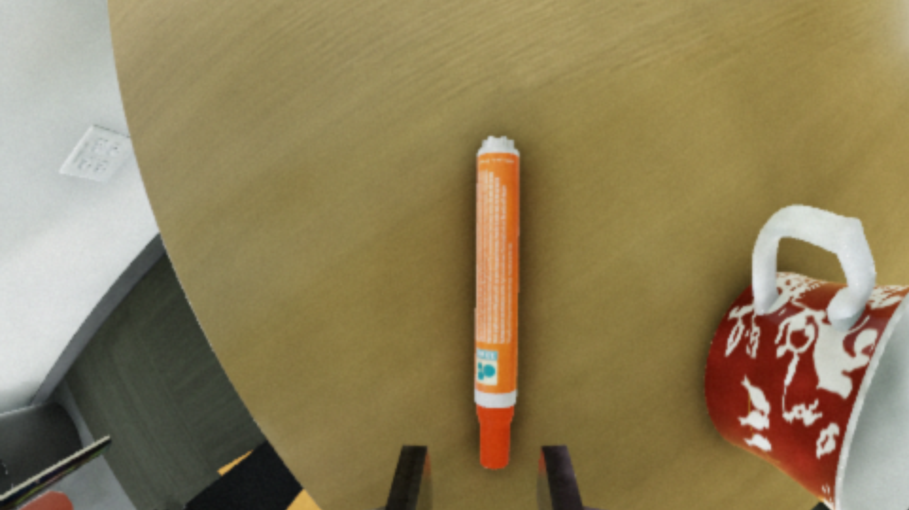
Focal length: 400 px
Prompt: Along the approach axis only, how far from the fingertips to the orange marker at pixel 490,352 in centimetres?
Response: 4.3

Prompt: I want to know the distance between the gripper fingertips and the red mug. In centimetres, please.
Response: 18.5

Prompt: In this picture, the spot at pixel 450,223 is left of the gripper or right?
Response: left

Prompt: Report the distance the spot at pixel 450,223 lies ahead of the fingertips along the gripper's heading. In centimetres, please.
Response: 7.0

Prompt: In the wrist view, how should the gripper be shifted to sit in line with the orange marker at pixel 490,352 in centimetres? Use signs: + is left and up.
Response: -0.2, +2.0

